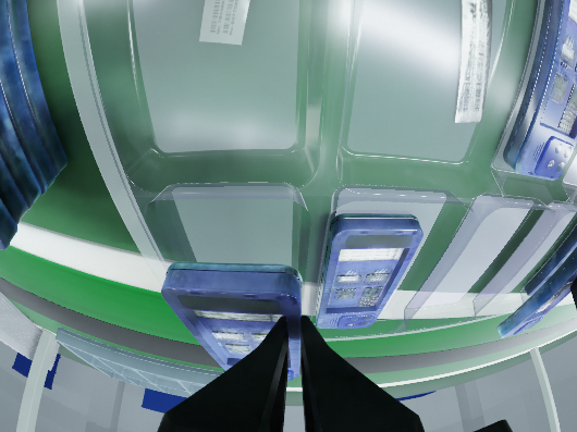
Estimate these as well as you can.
depth of the blue phone at pixel <354, 282>
Answer: roughly 17.1 cm
Which one is less deep in the scene, the surface at <216, 294> or the surface at <75, 299>?
Answer: the surface at <216, 294>
Estimate how far from the lens the surface at <434, 348> is.
Answer: roughly 34.8 cm
Can you tell how far the surface at <52, 264> is from the camera?
Answer: roughly 19.3 cm
How far is the surface at <347, 286> from the blue phone at pixel <354, 282>?
Answer: roughly 0.8 cm
Is the surface at <347, 286> nearer to the camera than the surface at <73, 279>, or the other way round?
Answer: the surface at <347, 286>
What's the range from the camera to the surface at <285, 294>?
Answer: roughly 8.3 cm
